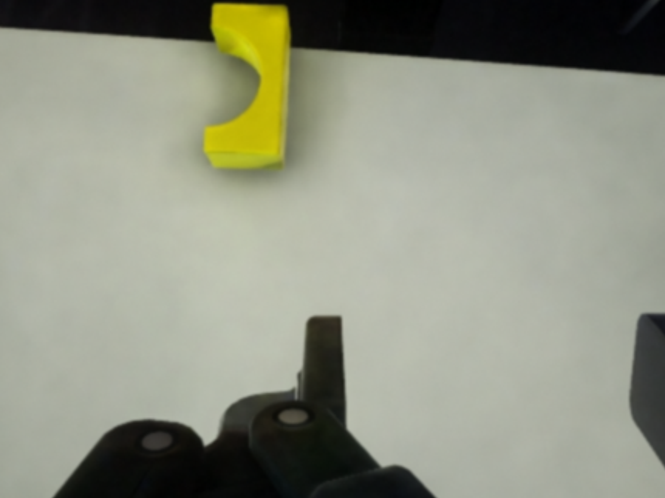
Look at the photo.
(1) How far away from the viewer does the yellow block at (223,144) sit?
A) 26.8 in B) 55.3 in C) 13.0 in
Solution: C
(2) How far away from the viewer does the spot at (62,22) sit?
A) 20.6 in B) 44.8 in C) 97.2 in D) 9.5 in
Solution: B
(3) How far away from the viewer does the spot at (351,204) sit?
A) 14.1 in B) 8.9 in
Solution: A
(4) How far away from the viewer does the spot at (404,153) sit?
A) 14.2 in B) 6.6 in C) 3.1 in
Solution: A
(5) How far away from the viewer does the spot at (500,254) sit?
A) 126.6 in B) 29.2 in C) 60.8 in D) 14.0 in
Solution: D
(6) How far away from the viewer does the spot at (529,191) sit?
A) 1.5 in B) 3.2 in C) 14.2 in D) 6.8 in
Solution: C
